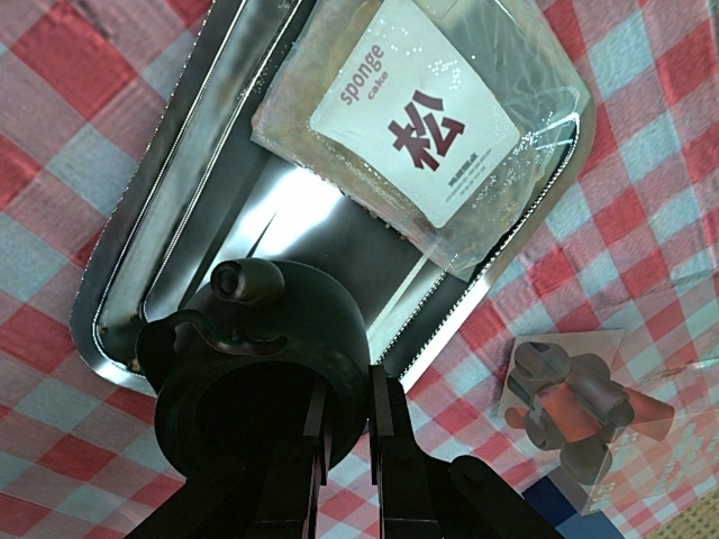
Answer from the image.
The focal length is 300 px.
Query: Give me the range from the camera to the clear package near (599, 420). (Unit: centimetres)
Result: 16.4 cm, roughly.
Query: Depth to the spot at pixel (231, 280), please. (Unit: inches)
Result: The depth is 3.7 in.
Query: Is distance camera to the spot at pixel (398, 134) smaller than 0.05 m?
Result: nope
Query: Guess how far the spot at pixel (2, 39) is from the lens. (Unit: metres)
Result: About 0.114 m from the camera.
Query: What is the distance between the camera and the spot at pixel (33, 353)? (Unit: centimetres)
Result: Roughly 15.8 cm.
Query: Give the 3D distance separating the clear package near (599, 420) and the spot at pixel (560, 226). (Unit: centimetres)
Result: Somewhere around 11.4 cm.
